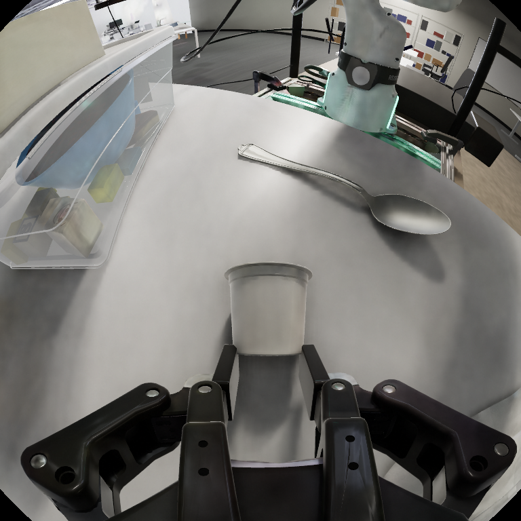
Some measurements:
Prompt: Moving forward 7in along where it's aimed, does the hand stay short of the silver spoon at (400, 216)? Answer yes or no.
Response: no

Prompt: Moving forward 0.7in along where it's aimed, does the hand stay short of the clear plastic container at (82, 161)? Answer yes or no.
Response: no

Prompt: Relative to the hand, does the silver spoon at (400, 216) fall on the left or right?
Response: right

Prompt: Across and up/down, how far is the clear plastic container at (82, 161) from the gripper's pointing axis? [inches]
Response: 4.7 to the left, then 4.7 up

